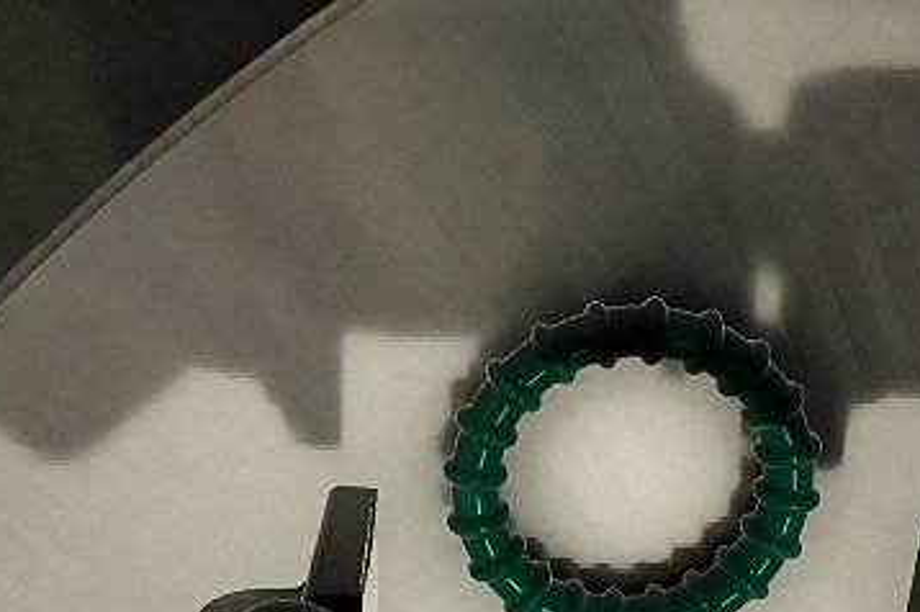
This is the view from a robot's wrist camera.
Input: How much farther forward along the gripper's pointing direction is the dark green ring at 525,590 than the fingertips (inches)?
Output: 0.5 inches.
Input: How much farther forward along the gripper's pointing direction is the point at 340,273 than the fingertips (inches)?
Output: 1.0 inches.
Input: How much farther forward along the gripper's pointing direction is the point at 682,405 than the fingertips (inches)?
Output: 1.0 inches.
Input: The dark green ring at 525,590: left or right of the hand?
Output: Left.
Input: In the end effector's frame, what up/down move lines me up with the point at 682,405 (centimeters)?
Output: Up by 1.0 centimeters.
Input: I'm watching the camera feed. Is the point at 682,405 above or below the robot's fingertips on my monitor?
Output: Above.
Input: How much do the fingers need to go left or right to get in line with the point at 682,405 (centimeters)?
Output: Right by 1.1 centimeters.
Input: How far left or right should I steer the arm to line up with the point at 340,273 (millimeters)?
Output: Left by 47 millimeters.
